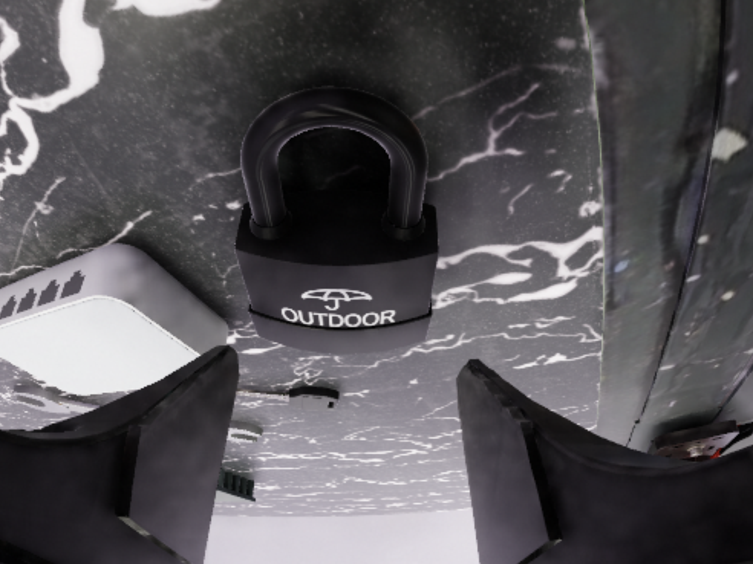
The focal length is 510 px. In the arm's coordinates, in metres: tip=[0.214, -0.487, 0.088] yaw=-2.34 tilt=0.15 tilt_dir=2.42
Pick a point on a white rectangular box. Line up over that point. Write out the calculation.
White rectangular box: at (74, 337)
Spot straight below the gripper: (347, 326)
Gap right in the image ~ -0.104 m
Gap up in the image ~ -0.024 m
Image right, in the arm's axes = (cos(yaw), sin(yaw)) = (cos(-2.34), sin(-2.34)) = (-0.696, -0.718)
Image up, in the arm's axes = (-sin(yaw), cos(yaw)) = (0.718, -0.696)
Move = gap right * image right + gap up * image up = -0.104 * (-0.696, -0.718) + (-0.024) * (0.718, -0.696) = (0.055, 0.091) m
Goal = tip + move = (0.214, -0.487) + (0.055, 0.091) = (0.269, -0.396) m
Length of the move = sqrt(0.055**2 + 0.091**2) = 0.106 m
Lined up before the move (within 0.02 m)? 0.106 >= 0.02, so no
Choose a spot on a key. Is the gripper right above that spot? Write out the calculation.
Key: at (323, 402)
Spot straight below the gripper: (347, 326)
Gap right in the image ~ -0.013 m
Gap up in the image ~ -0.130 m
Image right, in the arm's axes = (cos(yaw), sin(yaw)) = (cos(-2.34), sin(-2.34)) = (-0.696, -0.718)
Image up, in the arm's axes = (-sin(yaw), cos(yaw)) = (0.718, -0.696)
Move = gap right * image right + gap up * image up = -0.013 * (-0.696, -0.718) + (-0.130) * (0.718, -0.696) = (-0.084, 0.100) m
Goal = tip + move = (0.214, -0.487) + (-0.084, 0.100) = (0.130, -0.387) m
Length of the move = sqrt((-0.084)**2 + 0.100**2) = 0.131 m
Lined up (within 0.02 m)? 0.131 >= 0.02, so no
